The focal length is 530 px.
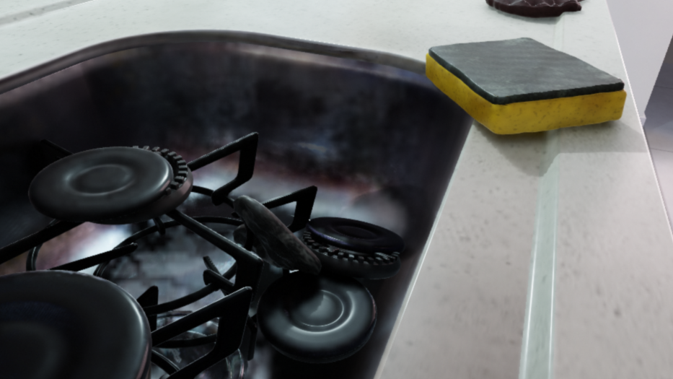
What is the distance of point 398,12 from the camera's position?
528 mm

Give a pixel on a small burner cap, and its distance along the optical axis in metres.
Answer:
(349,319), 0.319 metres

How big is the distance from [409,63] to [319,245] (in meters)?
0.158

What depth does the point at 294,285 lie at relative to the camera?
13.50 inches

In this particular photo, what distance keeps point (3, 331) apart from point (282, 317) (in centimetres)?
15.4

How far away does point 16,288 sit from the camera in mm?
212

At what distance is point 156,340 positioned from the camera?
0.745ft

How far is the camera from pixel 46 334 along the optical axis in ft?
0.639

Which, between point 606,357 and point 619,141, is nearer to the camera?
point 606,357

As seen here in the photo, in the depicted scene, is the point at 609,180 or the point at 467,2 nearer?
the point at 609,180

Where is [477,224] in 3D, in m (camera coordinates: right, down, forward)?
(0.059, 0.014, 0.222)

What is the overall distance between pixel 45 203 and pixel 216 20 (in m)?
0.258

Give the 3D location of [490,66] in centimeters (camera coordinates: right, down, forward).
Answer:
(9.4, -7.5, 32.6)

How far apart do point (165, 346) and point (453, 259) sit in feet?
0.661

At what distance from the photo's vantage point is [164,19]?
0.472 m

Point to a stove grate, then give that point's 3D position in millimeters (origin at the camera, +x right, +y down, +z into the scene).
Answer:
(213, 281), at (-71, 52, 306)

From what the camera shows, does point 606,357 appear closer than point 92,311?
Yes

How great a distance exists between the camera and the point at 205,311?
9.46 inches

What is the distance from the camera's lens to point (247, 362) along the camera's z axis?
1.083ft
